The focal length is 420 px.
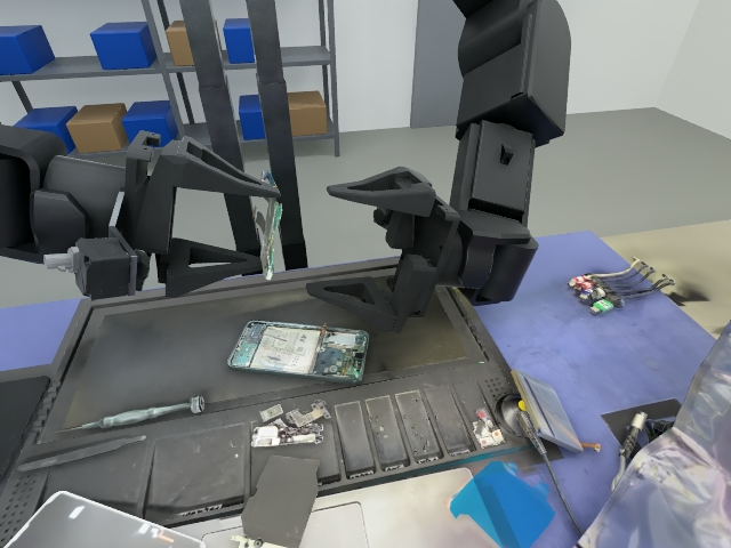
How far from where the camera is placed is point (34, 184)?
251 mm

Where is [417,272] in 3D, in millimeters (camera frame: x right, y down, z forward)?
(43, -1, 344)

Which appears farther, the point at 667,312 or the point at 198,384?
the point at 667,312

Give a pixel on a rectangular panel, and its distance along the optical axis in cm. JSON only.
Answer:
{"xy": [536, 403], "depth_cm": 37.5}

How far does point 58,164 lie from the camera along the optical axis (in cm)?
26.6

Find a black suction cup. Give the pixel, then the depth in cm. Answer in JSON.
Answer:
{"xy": [520, 419], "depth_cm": 36.7}

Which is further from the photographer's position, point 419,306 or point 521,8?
point 521,8

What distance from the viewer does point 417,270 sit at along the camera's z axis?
1.123 ft

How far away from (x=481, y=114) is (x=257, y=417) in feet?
1.301

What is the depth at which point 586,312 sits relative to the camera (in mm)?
511

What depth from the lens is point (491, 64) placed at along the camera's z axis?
48.4cm

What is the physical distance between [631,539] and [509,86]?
1.370 feet

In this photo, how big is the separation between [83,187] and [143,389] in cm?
23.3

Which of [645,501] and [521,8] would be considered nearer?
[645,501]

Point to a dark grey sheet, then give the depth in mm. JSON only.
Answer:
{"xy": [291, 501], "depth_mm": 328}

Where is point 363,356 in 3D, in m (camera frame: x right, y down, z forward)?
(-0.002, 0.087, 0.441)

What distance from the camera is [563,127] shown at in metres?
0.472

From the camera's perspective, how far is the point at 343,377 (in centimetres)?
42.1

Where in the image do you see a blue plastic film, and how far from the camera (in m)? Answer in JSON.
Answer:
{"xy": [500, 506], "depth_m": 0.325}

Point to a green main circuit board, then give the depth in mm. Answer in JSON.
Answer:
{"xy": [268, 252], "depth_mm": 332}

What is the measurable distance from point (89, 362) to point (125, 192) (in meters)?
0.272

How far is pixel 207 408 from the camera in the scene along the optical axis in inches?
15.84
